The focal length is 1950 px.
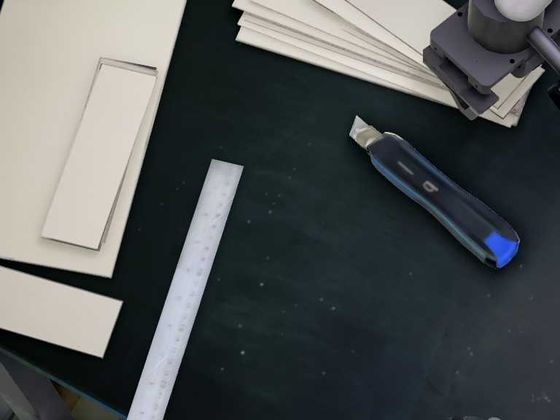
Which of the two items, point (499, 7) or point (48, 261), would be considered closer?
point (499, 7)

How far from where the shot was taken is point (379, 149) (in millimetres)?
1615

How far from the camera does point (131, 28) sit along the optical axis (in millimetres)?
1698

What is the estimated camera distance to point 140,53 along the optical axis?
1.688 metres

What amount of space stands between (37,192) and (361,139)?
276 mm

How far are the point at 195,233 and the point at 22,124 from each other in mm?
185

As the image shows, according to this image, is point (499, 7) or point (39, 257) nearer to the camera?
point (499, 7)

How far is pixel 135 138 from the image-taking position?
64.89 inches

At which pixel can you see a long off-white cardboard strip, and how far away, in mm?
[287, 51], 1675 mm

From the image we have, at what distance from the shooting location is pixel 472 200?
1591 mm

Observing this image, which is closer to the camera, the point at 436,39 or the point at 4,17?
the point at 436,39

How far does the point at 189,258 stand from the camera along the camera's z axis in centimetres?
161.1

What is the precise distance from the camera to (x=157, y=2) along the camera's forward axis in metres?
1.706

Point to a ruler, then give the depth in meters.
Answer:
(159, 376), 1.574 meters

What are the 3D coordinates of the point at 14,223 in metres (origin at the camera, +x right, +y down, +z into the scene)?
(-0.223, 0.011, 1.637)

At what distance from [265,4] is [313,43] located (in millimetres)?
55

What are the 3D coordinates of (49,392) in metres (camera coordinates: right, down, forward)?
(-0.246, 0.195, 2.084)

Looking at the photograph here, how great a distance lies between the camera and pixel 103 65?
167.7 centimetres

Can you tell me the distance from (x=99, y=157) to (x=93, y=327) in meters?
0.148
